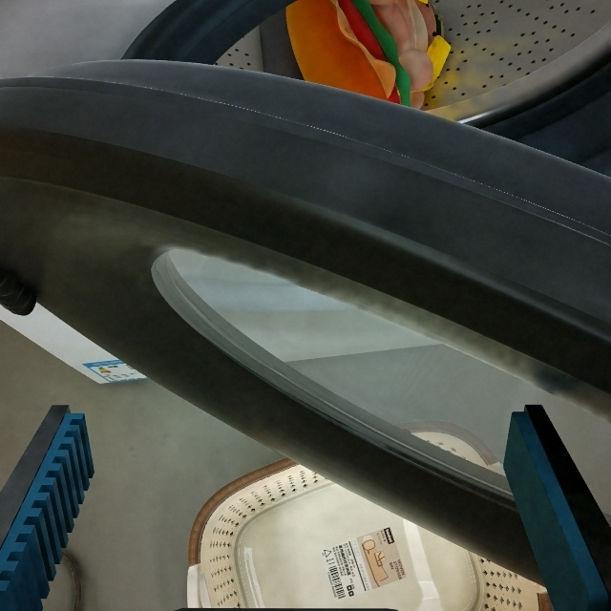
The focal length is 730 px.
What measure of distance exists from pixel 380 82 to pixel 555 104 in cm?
14.0

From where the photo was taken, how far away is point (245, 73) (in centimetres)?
15.7

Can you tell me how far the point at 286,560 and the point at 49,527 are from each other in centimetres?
66.7

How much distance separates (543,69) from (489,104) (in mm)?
44

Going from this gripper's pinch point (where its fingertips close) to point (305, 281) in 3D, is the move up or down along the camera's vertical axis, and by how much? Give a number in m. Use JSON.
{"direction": "up", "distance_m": 0.034}

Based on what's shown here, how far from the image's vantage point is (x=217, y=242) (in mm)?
153

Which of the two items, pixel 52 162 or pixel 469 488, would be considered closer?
pixel 52 162

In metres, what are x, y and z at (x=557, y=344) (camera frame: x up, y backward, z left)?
(-0.006, -0.118, -0.040)

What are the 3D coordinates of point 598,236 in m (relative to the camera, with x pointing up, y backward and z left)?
(0.011, -0.117, -0.047)

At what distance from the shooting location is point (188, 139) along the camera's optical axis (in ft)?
0.448

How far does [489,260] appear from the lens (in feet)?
0.380

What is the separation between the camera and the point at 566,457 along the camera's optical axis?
0.464ft

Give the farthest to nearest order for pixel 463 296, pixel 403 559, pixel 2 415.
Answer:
pixel 2 415, pixel 403 559, pixel 463 296

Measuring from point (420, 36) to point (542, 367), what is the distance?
55.6 centimetres

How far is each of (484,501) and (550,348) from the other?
370mm

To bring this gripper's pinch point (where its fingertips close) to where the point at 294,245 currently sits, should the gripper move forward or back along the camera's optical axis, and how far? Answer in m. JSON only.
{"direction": "back", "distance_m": 0.027}

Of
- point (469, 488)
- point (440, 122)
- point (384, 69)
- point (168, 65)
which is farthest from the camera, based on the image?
point (384, 69)

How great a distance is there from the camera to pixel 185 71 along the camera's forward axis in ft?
0.535

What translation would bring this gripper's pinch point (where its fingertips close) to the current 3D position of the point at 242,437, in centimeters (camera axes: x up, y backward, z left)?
(-11.6, -64.8, 6.8)

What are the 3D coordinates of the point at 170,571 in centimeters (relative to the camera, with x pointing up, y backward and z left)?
(-27.8, -76.8, 14.1)

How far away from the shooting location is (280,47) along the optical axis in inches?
26.05

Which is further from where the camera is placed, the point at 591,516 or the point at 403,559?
the point at 403,559

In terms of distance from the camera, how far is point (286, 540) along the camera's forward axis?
0.769 metres

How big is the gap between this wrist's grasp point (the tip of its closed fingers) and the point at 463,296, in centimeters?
5.7

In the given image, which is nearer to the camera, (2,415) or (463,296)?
(463,296)

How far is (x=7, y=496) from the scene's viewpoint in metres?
0.132
